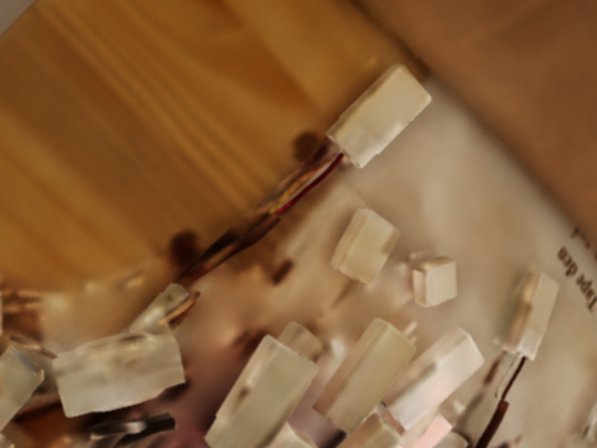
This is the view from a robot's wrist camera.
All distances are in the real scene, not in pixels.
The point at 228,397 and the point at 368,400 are 3.5 cm apart.
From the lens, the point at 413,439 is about 17.7 cm away.
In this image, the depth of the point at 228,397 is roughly 14.3 cm.
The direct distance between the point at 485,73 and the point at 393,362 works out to 9.0 cm.
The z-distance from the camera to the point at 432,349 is 16.3 cm.
